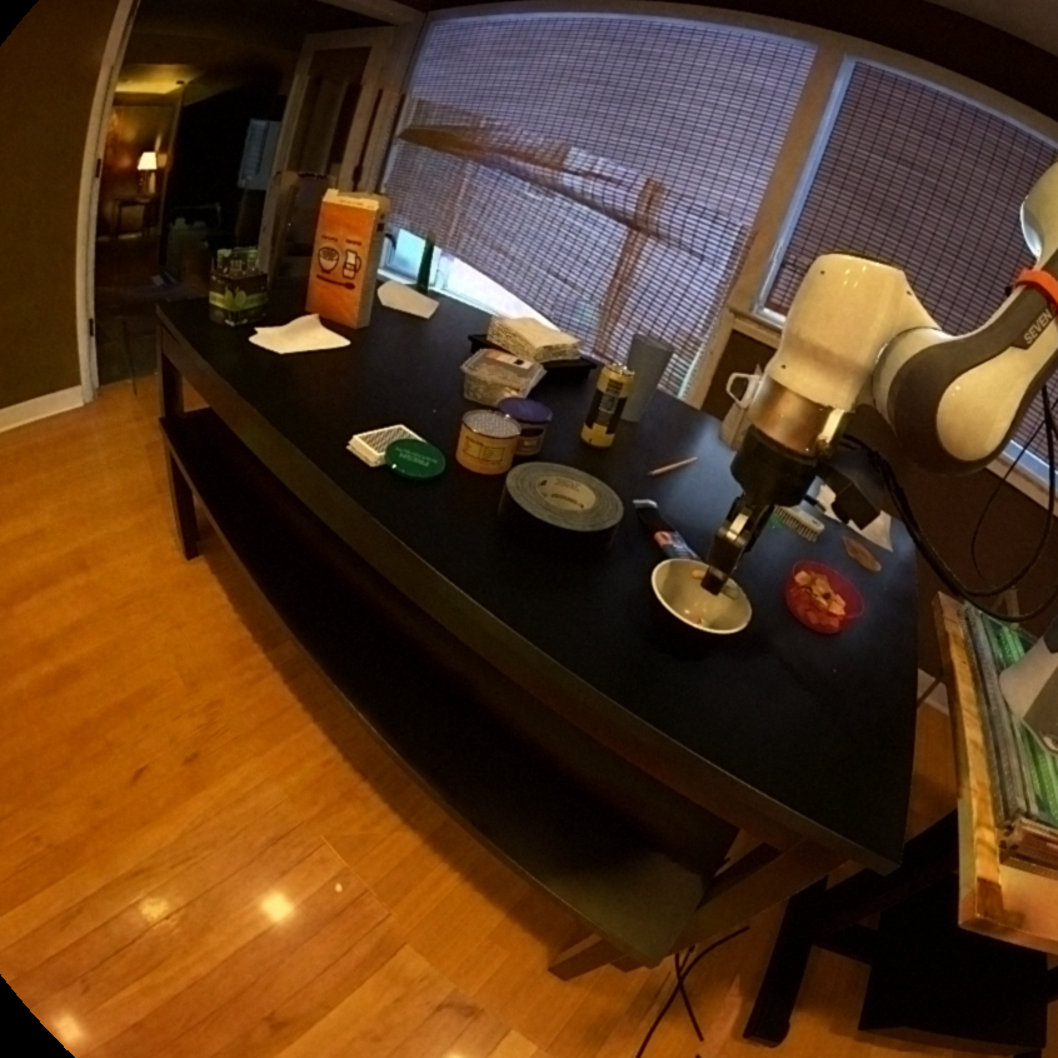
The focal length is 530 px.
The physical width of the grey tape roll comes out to 14.6 cm.
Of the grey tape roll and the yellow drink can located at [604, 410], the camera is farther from the yellow drink can.
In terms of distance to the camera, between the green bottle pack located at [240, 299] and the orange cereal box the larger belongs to the orange cereal box.
